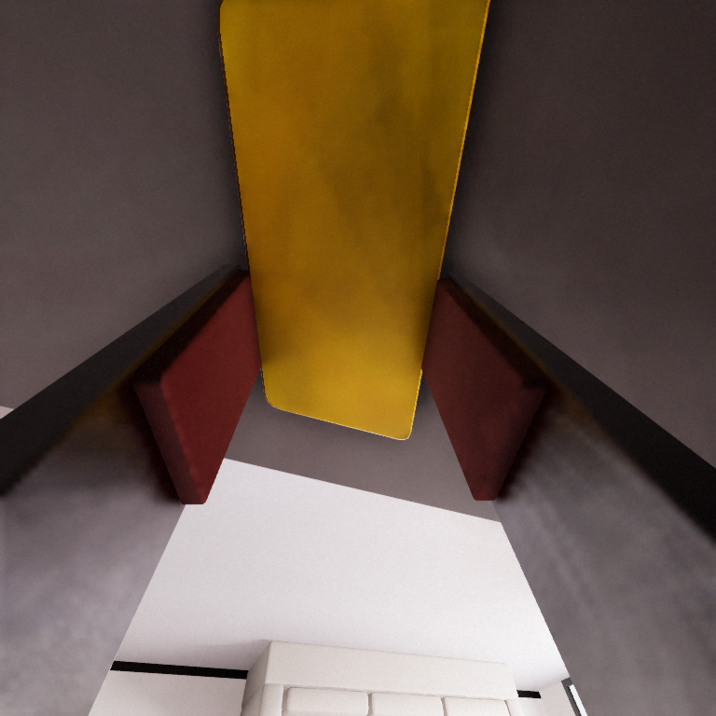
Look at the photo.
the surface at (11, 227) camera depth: 71 mm
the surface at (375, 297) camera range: 70 mm
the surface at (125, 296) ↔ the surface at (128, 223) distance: 19 mm
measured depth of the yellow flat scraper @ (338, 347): 76 mm
